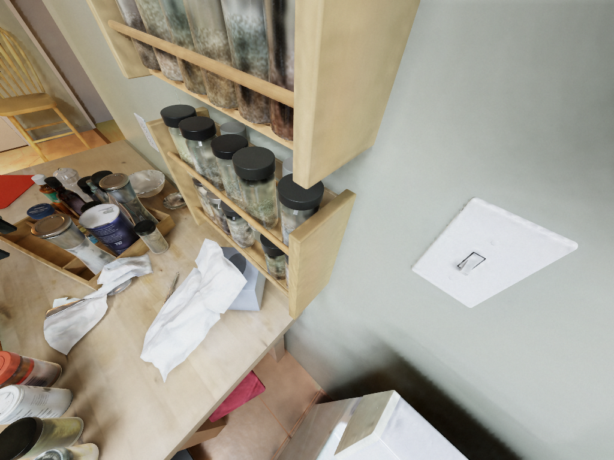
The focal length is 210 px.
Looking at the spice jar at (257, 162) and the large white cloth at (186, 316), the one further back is the large white cloth.
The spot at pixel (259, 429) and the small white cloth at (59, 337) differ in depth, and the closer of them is the small white cloth at (59, 337).
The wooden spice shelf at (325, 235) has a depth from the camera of 242 mm.
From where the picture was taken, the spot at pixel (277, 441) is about 1060 mm away.
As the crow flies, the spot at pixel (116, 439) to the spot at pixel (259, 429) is 930 mm.
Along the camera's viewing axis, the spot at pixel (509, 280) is 181 mm out.
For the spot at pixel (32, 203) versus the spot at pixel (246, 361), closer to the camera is the spot at pixel (246, 361).
